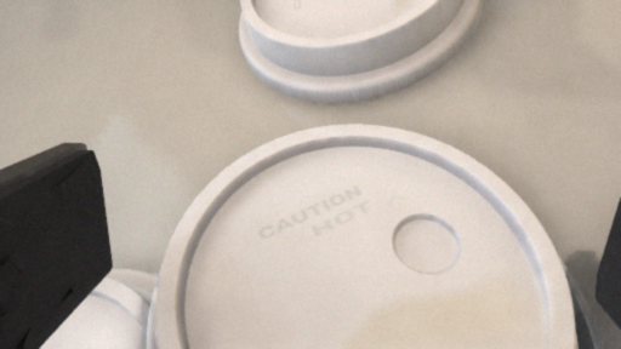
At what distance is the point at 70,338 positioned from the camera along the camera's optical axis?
0.109 metres

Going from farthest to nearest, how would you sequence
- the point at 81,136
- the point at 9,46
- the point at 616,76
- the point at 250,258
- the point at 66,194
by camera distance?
the point at 9,46 → the point at 81,136 → the point at 616,76 → the point at 250,258 → the point at 66,194

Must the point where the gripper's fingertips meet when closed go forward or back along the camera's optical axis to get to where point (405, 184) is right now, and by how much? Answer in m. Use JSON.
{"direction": "forward", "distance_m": 0.022}

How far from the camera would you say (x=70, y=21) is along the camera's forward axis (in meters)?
0.221

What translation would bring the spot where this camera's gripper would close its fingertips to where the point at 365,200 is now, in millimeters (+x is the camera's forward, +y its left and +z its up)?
(20, -6, 3)

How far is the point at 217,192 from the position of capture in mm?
99

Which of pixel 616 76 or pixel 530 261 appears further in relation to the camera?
pixel 616 76

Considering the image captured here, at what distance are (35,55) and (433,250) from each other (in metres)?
0.208

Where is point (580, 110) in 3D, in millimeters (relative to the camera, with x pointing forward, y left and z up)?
(125, -74, 18)

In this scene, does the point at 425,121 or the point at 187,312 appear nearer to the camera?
the point at 187,312

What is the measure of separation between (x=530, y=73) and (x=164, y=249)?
4.80 inches

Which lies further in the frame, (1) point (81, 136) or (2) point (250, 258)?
(1) point (81, 136)

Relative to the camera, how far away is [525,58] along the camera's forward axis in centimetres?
13.9

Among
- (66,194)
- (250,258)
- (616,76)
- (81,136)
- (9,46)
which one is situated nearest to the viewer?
(66,194)

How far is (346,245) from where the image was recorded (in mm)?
93

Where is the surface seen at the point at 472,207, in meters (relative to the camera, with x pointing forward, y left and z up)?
(0.098, -0.035, -0.007)

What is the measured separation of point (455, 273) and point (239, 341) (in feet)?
0.142

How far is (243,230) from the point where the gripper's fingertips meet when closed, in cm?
2.7

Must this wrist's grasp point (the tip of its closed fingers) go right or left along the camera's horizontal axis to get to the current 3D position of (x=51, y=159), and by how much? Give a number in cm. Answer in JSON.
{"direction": "left", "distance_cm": 4.7}

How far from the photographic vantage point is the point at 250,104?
0.523 ft

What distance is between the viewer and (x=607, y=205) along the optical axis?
0.110 m

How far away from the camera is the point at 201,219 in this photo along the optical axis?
3.76 inches

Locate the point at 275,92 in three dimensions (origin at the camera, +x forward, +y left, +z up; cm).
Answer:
(15.9, 1.2, 2.9)

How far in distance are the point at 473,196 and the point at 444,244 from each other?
1.3 centimetres

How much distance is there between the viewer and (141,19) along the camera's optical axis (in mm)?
206

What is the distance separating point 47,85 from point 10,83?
0.024 meters
